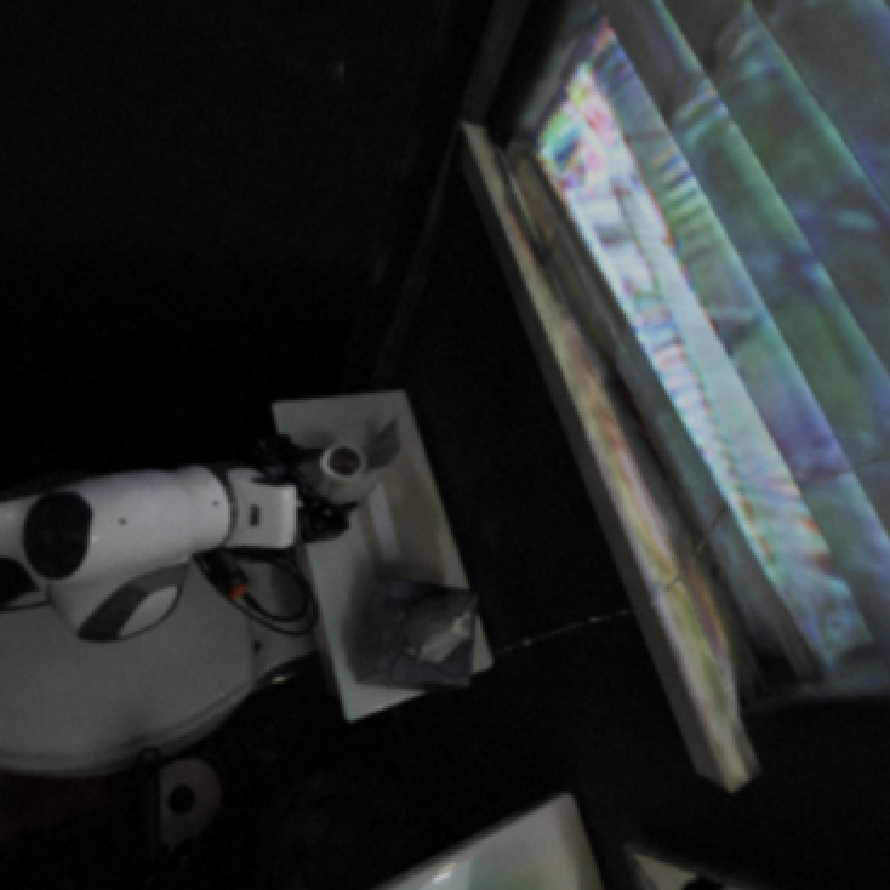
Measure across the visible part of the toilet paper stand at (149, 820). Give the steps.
Real size ≈ 15.8 cm
Edges: (116, 806), (203, 842)
Size in the image = √((203 - 116)² + (842 - 806)²) = 94 px
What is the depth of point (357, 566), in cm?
73.4
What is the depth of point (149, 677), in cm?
89.4
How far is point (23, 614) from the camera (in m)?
0.87
